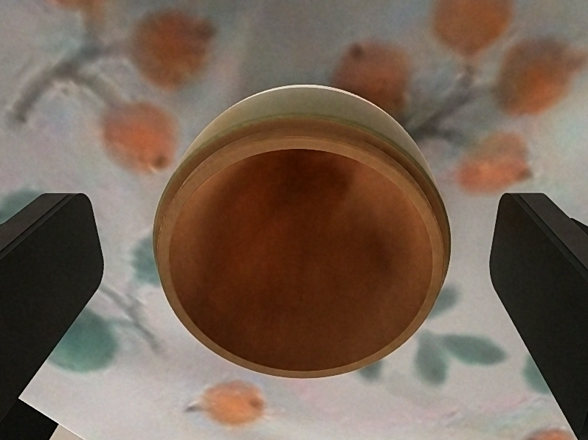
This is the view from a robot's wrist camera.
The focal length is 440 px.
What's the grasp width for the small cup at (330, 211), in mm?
Around 52 mm.
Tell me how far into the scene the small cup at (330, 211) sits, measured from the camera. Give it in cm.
Around 12.2 cm.
